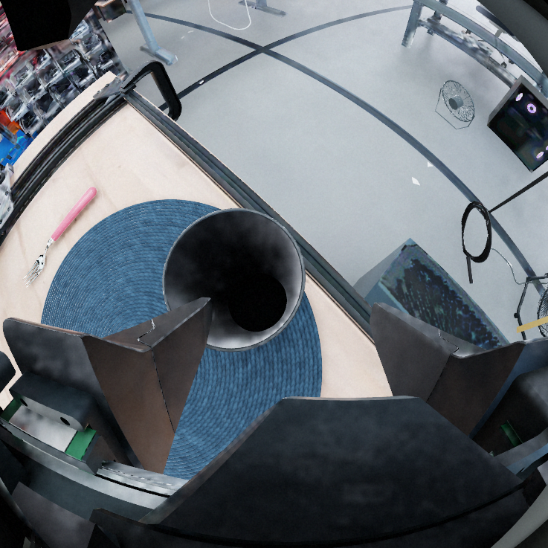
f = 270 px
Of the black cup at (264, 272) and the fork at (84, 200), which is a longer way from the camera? the fork
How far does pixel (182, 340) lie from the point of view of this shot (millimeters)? 78 mm
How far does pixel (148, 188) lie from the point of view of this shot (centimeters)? 30.3 cm
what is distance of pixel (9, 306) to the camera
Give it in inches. 11.1 in
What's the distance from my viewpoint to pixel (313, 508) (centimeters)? 1.5 cm
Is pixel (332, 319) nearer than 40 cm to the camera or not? yes
